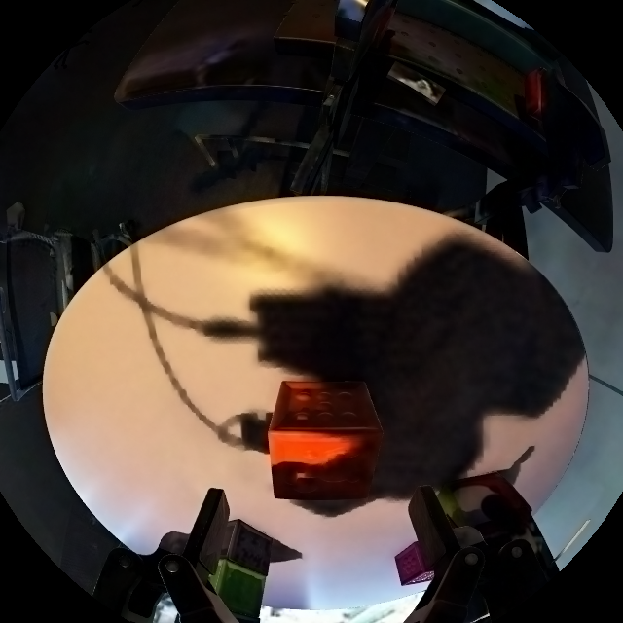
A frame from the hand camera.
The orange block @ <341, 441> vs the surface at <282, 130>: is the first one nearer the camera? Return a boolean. True
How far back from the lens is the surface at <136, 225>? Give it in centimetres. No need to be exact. 112
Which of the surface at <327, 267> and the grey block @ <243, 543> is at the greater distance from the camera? grey block @ <243, 543>
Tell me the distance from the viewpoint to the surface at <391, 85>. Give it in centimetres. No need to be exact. 13
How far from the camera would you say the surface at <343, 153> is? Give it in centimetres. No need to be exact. 78
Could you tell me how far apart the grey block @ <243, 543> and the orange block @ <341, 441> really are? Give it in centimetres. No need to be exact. 21
